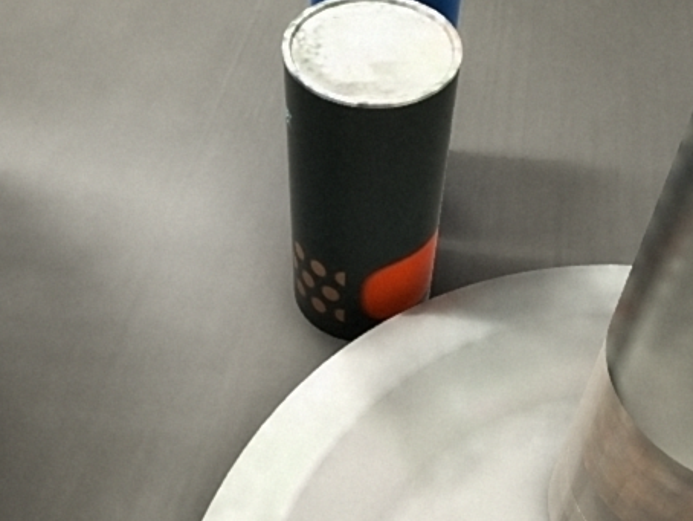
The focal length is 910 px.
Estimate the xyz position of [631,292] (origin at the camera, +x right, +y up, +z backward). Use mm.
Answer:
(50, -6, -162)

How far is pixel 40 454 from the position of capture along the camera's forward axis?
0.236 m

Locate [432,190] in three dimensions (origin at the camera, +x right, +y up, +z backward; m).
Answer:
(0.021, 0.017, -0.221)

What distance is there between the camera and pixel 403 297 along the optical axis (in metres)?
0.247

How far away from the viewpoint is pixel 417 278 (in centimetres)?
24.6

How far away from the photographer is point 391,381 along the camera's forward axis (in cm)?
22.9

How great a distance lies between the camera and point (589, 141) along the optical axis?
314mm

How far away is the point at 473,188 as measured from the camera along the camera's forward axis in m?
0.299

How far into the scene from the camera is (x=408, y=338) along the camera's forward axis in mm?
237

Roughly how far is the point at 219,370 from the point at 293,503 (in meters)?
0.055

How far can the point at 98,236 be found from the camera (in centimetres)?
28.3

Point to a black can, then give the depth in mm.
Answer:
(361, 220), 219 mm
